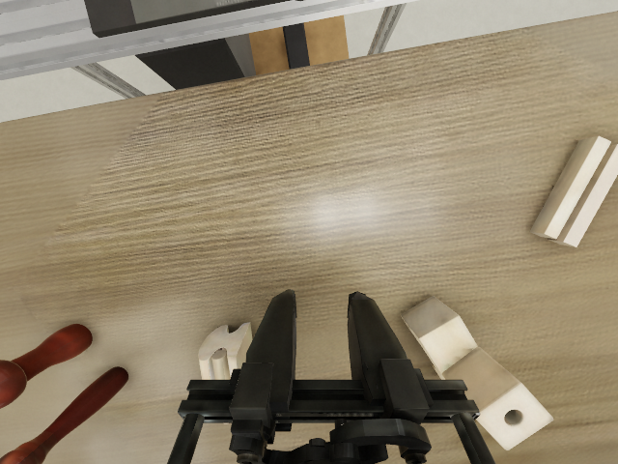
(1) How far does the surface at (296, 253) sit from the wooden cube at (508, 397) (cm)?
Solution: 14.1 centimetres
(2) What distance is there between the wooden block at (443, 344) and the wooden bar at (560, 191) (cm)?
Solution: 13.2 centimetres
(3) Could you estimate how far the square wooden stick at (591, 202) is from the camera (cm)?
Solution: 14.7 centimetres
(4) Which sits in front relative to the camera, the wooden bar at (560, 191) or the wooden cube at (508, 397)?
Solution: The wooden cube
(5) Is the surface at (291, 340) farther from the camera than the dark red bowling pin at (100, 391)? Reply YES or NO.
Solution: NO
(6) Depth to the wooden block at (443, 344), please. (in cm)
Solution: 14.0 centimetres
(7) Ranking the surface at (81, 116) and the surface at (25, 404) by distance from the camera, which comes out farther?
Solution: The surface at (25, 404)
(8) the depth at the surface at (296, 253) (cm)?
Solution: 16.4 centimetres
